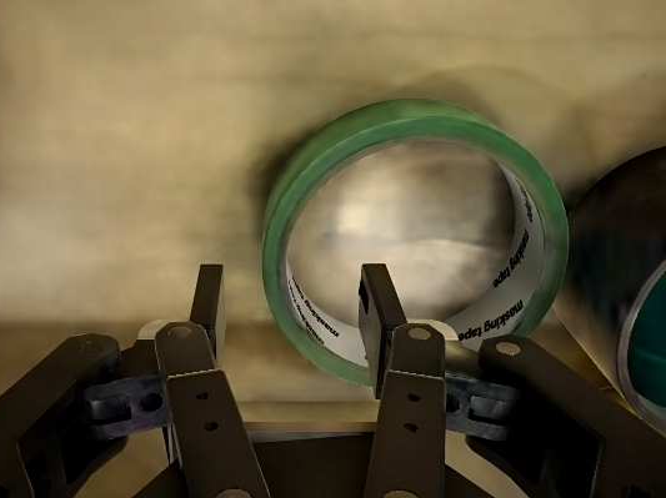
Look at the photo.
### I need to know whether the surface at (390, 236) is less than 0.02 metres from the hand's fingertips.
no

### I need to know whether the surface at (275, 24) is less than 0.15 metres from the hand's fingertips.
yes

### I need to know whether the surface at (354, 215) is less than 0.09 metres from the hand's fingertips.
yes

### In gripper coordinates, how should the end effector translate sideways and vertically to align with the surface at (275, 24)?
0.004 metres to the left / 0.075 metres up

